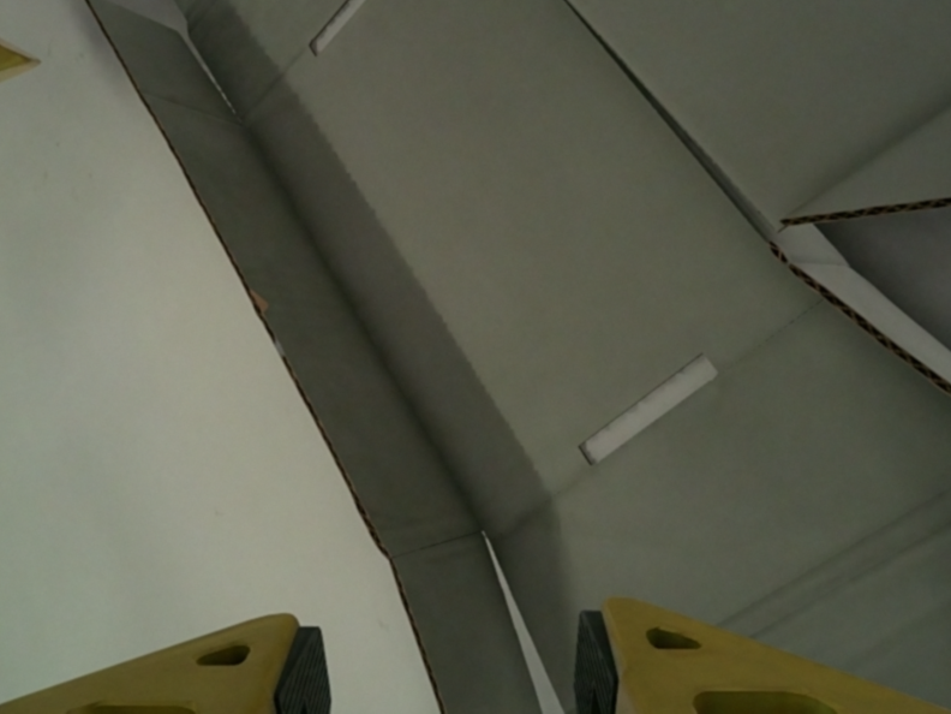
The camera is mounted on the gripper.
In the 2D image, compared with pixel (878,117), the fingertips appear lower.
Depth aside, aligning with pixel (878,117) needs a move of 6.4 cm right and 4.5 cm up.
